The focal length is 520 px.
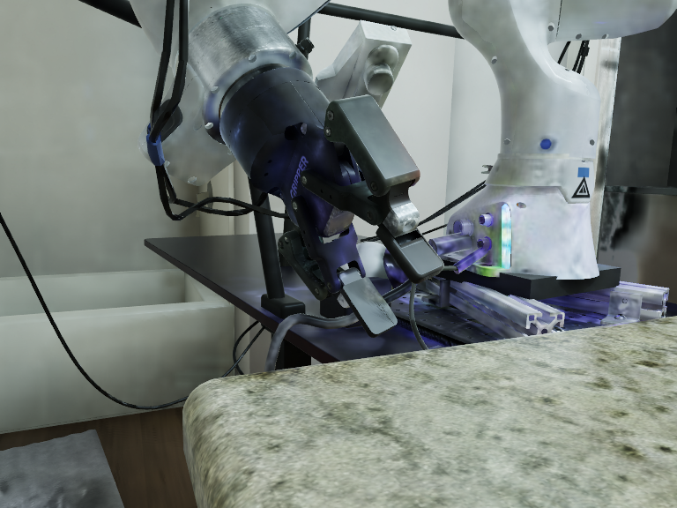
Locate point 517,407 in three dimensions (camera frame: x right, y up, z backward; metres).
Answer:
(0.060, -0.051, -0.173)

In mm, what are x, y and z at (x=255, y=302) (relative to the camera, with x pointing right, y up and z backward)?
(-121, -70, -748)

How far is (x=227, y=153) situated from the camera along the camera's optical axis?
1.297ft

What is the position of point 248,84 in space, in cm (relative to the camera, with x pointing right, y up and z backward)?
(-5.7, 10.7, -32.7)

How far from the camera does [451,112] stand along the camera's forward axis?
6.637 feet

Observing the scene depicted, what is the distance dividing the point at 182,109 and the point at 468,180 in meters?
1.716

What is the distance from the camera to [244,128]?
325 millimetres

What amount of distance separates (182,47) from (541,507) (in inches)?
10.29

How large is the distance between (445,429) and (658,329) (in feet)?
0.563

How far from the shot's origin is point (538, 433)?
0.155 metres

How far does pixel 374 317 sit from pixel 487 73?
171.1 cm

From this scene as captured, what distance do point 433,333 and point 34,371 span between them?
5.565ft

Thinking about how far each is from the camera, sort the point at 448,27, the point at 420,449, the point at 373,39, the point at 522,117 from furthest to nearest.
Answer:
the point at 448,27
the point at 522,117
the point at 373,39
the point at 420,449

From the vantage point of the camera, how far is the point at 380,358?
0.215m

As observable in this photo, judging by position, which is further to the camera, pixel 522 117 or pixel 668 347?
pixel 522 117

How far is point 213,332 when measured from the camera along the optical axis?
6.608ft

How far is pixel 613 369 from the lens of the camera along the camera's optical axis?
8.23 inches

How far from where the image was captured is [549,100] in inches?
22.78

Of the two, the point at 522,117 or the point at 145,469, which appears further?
the point at 145,469

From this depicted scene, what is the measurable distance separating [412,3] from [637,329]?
189.3cm

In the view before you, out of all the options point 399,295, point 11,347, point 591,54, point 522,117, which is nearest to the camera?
point 522,117

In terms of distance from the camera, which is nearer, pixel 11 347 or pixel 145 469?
pixel 145 469

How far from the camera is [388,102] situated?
192.3cm
